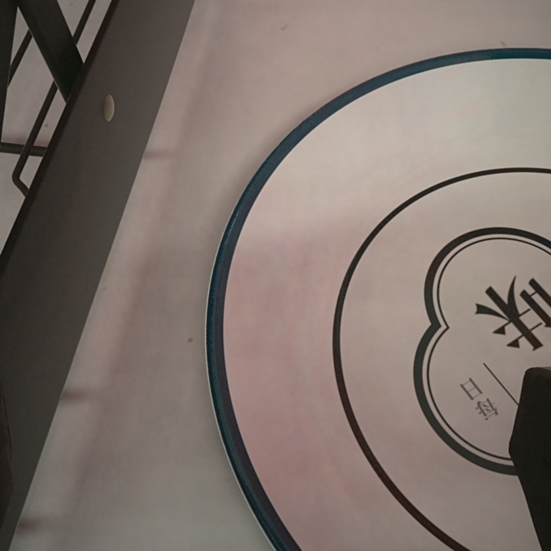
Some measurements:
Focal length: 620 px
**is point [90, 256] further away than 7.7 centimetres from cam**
yes

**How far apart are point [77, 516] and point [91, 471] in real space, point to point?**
About 1.2 centimetres.

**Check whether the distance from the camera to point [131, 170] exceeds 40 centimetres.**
no

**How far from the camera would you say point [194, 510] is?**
Approximately 17.0 centimetres.

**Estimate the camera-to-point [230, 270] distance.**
Approximately 17.7 centimetres.

